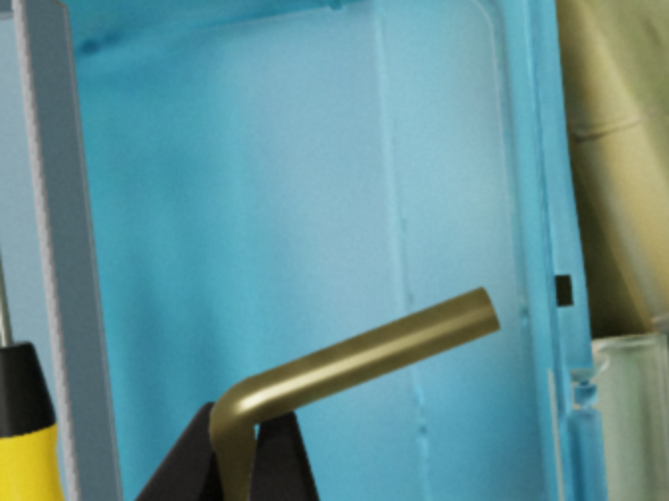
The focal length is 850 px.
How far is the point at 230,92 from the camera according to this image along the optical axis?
9.87 inches

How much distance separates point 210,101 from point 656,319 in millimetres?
142

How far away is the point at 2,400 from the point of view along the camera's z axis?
0.177m

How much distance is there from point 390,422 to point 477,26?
115 mm

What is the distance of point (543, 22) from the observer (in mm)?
168

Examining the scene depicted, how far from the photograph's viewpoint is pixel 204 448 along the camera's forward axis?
0.086 metres

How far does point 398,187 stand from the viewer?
9.53 inches

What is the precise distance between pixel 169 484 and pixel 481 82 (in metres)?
0.180

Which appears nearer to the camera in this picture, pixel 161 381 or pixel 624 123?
pixel 624 123

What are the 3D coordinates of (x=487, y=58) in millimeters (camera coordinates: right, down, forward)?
(42, -53, 234)

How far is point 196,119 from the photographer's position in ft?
0.831

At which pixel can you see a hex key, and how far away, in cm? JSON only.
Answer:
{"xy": [414, 345], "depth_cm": 7.8}

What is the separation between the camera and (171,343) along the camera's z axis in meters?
0.260

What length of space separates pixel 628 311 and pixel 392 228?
0.069 m

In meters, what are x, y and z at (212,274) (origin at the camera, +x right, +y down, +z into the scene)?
(-0.037, 0.007, 0.256)

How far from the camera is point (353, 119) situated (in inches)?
9.59

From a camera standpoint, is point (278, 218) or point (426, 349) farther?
point (278, 218)

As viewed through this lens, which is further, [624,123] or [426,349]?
[624,123]
